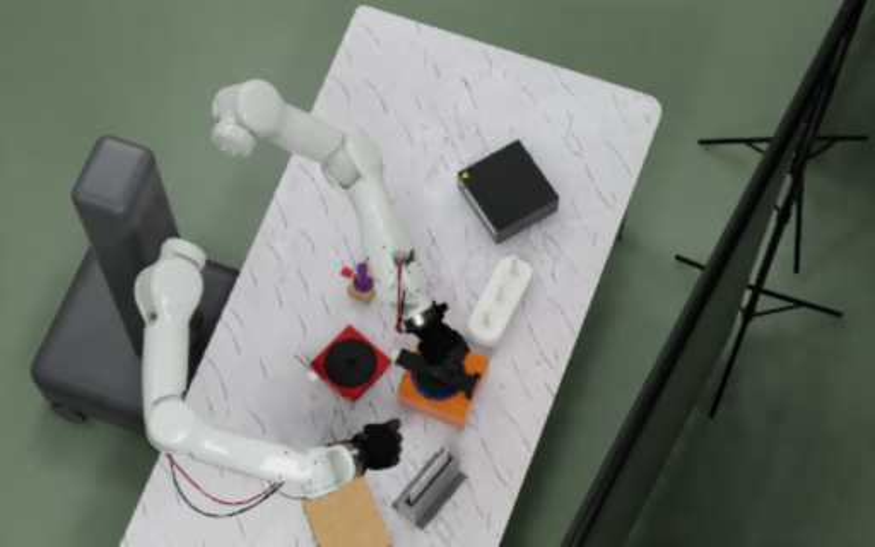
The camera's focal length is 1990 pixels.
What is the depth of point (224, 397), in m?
4.570
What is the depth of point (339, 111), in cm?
485.8
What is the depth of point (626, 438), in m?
3.354
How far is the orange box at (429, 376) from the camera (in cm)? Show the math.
Actual span ≈ 20.2 cm
Edges: (395, 363), (478, 395)
Span in pixels = √((478 − 395)² + (395 − 363)²) = 89 px
Distance = focal length × actual span ÷ span in pixels = 1990 × 20.2 ÷ 89 = 451.7 cm
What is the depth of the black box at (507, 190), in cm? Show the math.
Actual span ≈ 19.3 cm
Edges: (485, 157), (530, 225)
Span in pixels = √((530 − 485)² + (225 − 157)²) = 82 px
Distance = focal length × actual span ÷ span in pixels = 1990 × 19.3 ÷ 82 = 468.4 cm
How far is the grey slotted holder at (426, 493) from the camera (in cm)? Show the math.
Actual span ≈ 17.3 cm
Edges: (406, 517), (457, 458)
Span in pixels = √((457 − 406)² + (517 − 458)²) = 78 px
Distance = focal length × actual span ÷ span in pixels = 1990 × 17.3 ÷ 78 = 441.4 cm
